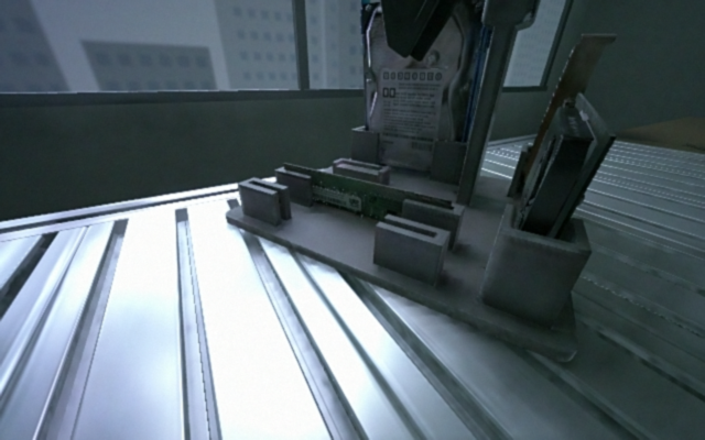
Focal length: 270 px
(1) Find the depth of the grey parts holder tray at pixel (433, 259).
1: 72 millimeters
2: 413 millimeters
3: 129 millimeters
4: 231 millimeters
Solution: 3
(2) Give me the depth of the spot at (7, 339).
1: 60 millimeters
2: 114 millimeters
Solution: 2
(3) How far does the camera sit from the gpu at pixel (575, 128)?
1: 107 millimeters
2: 50 millimeters
Solution: 1
